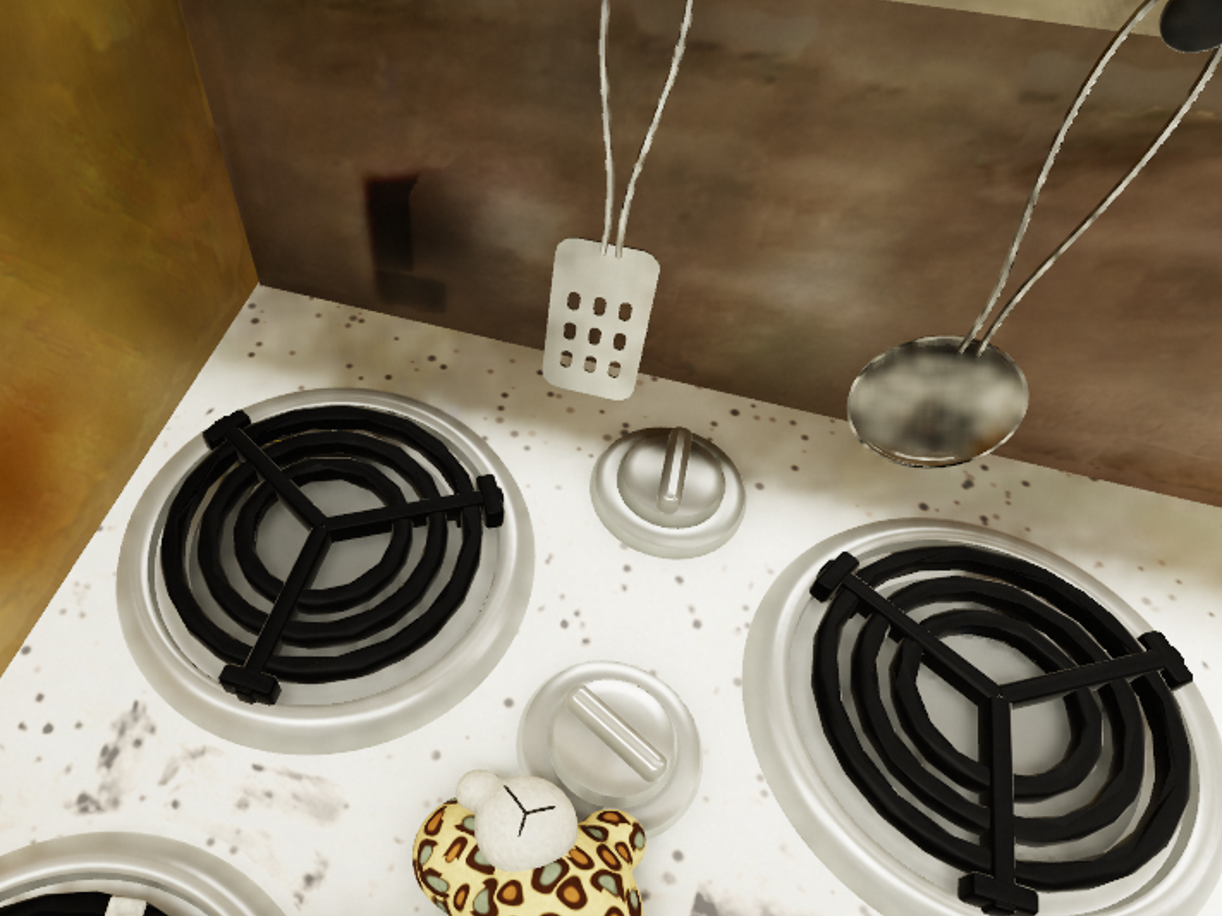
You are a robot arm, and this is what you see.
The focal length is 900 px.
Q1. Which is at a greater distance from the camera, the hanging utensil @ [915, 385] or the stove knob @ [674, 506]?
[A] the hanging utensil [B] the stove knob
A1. [B]

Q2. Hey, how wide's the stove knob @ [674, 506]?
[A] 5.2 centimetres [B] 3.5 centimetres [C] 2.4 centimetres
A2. [A]

